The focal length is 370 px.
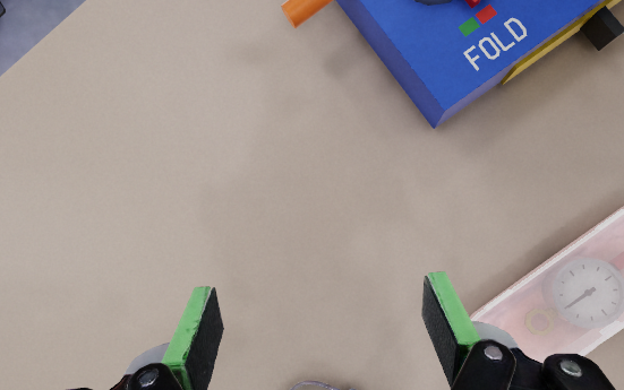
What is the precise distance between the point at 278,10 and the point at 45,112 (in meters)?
0.22

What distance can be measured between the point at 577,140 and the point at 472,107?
0.252ft

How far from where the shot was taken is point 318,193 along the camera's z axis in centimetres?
28.6

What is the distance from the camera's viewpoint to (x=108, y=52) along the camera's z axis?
0.33m

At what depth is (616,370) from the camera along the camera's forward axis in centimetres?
23.9

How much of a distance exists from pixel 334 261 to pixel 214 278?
9.8 cm

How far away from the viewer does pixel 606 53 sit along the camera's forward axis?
26.1 cm

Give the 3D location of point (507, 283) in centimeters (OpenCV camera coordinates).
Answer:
(14.3, 6.4, 25.7)

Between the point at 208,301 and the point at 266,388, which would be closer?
the point at 208,301

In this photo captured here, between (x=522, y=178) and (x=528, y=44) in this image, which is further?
(x=522, y=178)

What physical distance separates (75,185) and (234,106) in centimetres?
15.4

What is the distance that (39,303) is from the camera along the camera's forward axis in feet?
1.04

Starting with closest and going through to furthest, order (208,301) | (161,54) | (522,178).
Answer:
(208,301) < (522,178) < (161,54)

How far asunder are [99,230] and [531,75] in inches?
14.28

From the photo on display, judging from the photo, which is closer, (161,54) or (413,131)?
(413,131)

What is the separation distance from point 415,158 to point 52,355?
0.34 meters

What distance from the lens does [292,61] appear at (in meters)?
0.30

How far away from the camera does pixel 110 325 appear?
304mm

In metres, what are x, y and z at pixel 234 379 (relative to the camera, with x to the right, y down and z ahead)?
(-0.060, 0.146, 0.283)

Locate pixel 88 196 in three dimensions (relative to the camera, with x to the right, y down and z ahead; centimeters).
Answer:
(-18.7, 0.2, 31.9)

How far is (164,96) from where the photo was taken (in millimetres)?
316

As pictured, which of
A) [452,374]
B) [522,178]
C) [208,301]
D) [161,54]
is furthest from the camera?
[161,54]

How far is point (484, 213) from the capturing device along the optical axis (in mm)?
264
